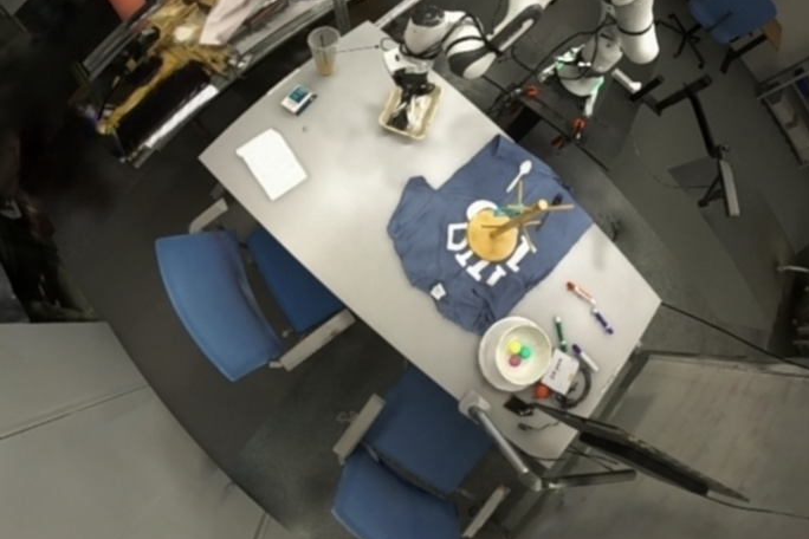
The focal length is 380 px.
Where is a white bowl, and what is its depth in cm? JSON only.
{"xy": [541, 361], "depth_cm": 112.3}
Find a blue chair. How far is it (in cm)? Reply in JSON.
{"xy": [432, 414], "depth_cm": 135.3}
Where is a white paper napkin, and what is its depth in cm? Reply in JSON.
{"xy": [273, 149], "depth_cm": 101.6}
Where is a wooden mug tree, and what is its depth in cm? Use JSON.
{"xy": [492, 239], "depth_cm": 115.1}
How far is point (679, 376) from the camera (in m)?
1.643
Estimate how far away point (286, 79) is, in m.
1.048
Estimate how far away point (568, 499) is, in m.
1.634
